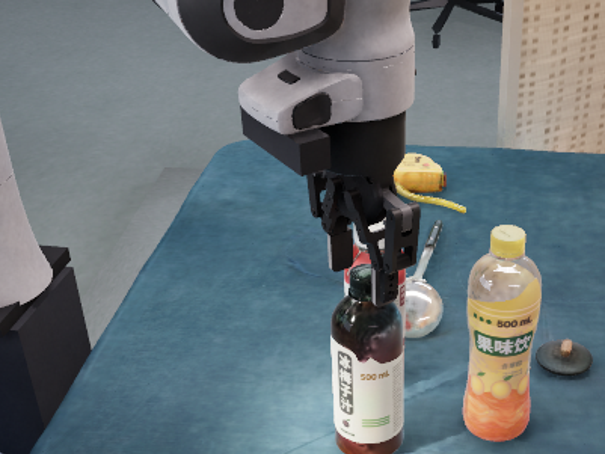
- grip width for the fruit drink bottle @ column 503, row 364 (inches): 2.3
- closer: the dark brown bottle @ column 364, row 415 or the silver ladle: dark brown bottle
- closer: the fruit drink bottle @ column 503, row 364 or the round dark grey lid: fruit drink bottle
